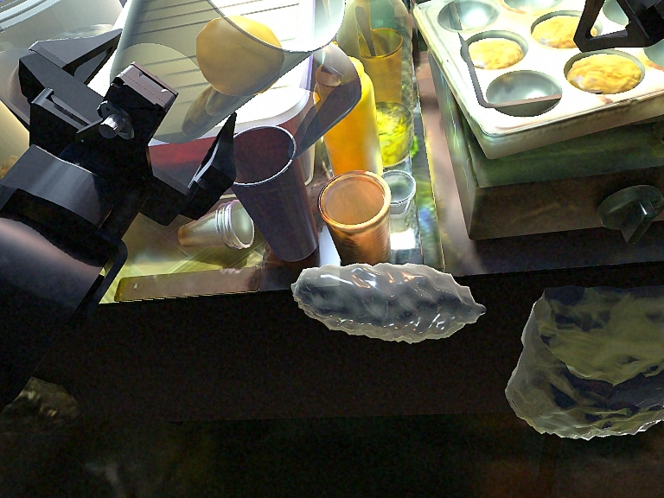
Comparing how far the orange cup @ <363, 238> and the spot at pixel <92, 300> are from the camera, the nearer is the spot at pixel <92, 300>.
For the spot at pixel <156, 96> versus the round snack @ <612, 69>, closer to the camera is the spot at pixel <156, 96>.
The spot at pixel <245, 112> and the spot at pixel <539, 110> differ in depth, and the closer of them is the spot at pixel <539, 110>.
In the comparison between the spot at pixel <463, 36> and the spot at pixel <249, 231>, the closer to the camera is the spot at pixel <463, 36>.
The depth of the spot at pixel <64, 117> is 25.0 cm.
